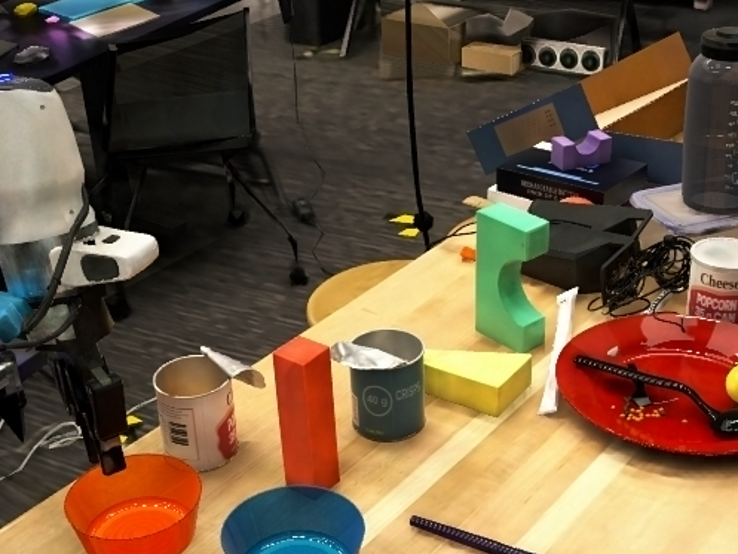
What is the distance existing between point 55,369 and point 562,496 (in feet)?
1.565

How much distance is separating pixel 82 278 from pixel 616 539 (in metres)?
0.505

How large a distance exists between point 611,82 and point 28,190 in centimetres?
126.7

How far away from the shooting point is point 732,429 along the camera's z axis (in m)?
1.072

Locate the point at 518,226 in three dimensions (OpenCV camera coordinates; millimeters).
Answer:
(157, -53, 1180)

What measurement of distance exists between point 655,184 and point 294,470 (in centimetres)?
79.8

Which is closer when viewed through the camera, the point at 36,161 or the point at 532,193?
the point at 36,161

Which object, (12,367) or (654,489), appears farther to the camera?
(12,367)

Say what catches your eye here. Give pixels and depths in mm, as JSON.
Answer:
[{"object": "orange bowl", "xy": [152, 486], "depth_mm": 1023}, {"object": "yellow block", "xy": [469, 383], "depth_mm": 1134}, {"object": "green upright block", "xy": [520, 321], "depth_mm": 1229}, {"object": "smoky flask", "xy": [726, 52], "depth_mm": 1305}]

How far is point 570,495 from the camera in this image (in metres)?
1.019

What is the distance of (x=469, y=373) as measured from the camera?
113.9 cm

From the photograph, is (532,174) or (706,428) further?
(532,174)

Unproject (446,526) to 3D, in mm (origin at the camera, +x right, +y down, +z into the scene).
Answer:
(67, 217, 970)

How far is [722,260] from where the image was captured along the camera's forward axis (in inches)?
48.55

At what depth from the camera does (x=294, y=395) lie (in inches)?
38.44

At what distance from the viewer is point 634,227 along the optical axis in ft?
4.586

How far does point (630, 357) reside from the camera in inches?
47.97

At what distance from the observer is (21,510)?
8.511 ft
